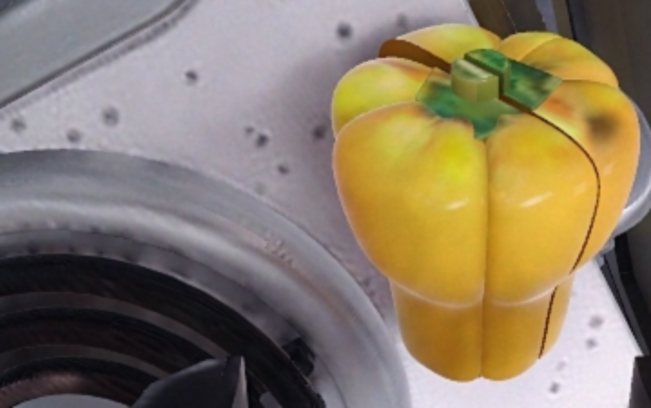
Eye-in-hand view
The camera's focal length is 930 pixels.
Operator: Say which is nearer to the lens: pixel <149, 87> or pixel <456, 258>.
Robot: Pixel <456, 258>.
Operator: i need the depth for pixel <204, 138>
I need it in millimetres.
Robot: Roughly 188 millimetres.
Operator: I want to know how far pixel <19, 160> is from the camera. I need it in millimetres.
Robot: Roughly 188 millimetres.
